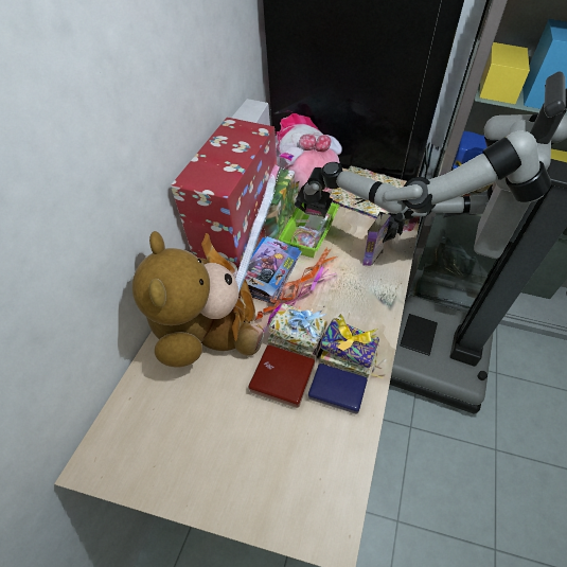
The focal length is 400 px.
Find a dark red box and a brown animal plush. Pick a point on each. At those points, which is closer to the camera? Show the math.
Dark red box: at (278, 366), depth ≈ 114.3 cm
Brown animal plush: at (210, 304), depth ≈ 103.1 cm
Comparison: 103.1 < 114.3
Closer: brown animal plush
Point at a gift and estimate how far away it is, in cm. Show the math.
Location: (288, 324)
Edges: (293, 342), (302, 310)
Apparent size = √((302 - 293)² + (342 - 310)²) = 33 px
Real size ≈ 9.6 cm
Distance = focal length × real size / apparent size = 400 × 9.6 / 33 = 116.4 cm
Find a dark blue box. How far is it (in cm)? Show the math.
Location: (336, 390)
Edges: (312, 380), (363, 396)
Apparent size = √((363 - 312)² + (396 - 380)²) = 53 px
Real size ≈ 14.7 cm
Distance = focal length × real size / apparent size = 400 × 14.7 / 53 = 110.9 cm
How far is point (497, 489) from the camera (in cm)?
176.9
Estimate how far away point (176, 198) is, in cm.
115.4
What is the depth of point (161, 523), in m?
1.608
